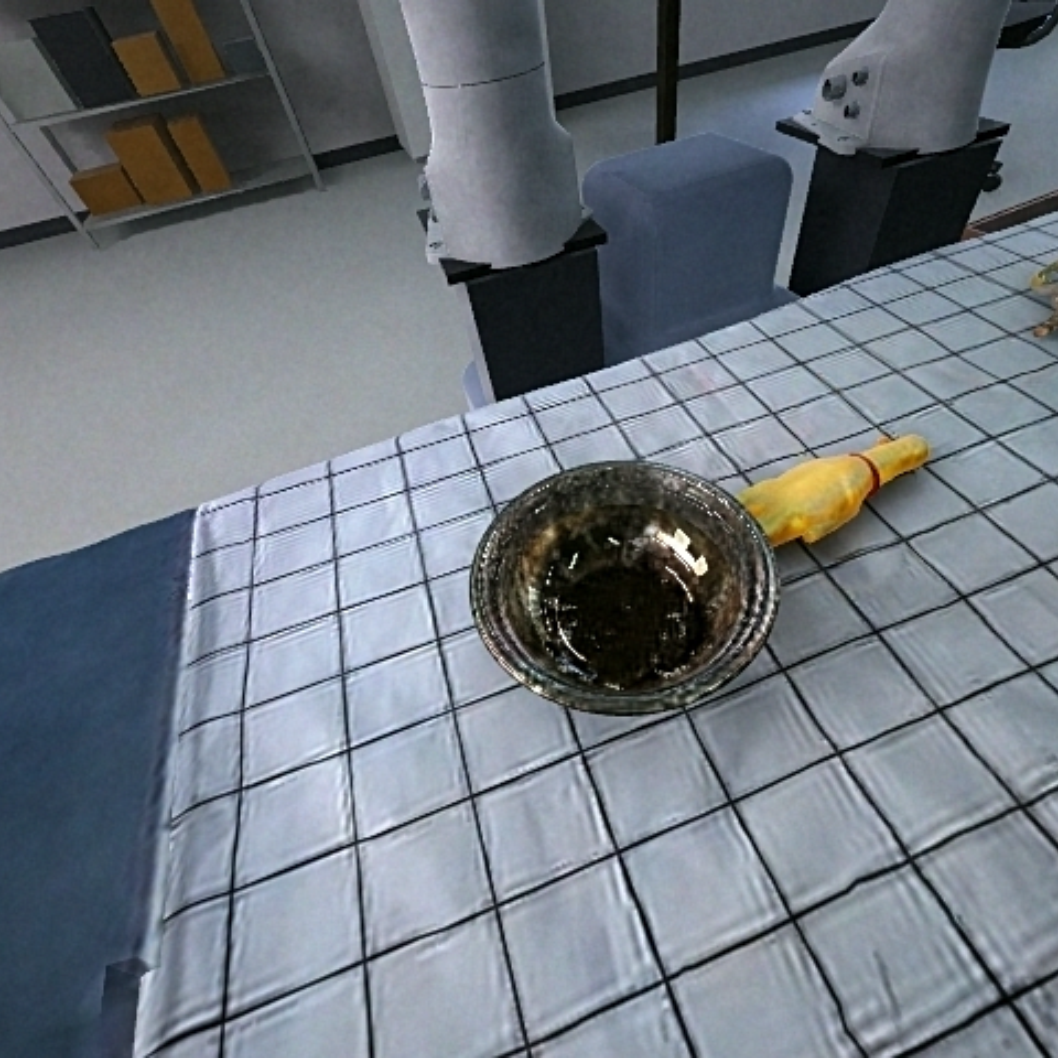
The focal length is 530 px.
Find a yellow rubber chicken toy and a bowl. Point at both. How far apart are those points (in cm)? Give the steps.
Yellow rubber chicken toy: pixel (799, 494), depth ≈ 25.9 cm
Bowl: pixel (622, 591), depth ≈ 26.7 cm
Difference in the image plane ≈ 9.9 cm
Depth difference = 26.7 − 25.9 = 0.8 cm
Total distance = √(difference in the image plane² + depth difference²) = √(9.9² + 0.8²) = 9.9 cm
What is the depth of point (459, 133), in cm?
45.7
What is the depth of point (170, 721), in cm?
25.1
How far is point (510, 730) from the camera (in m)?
0.230
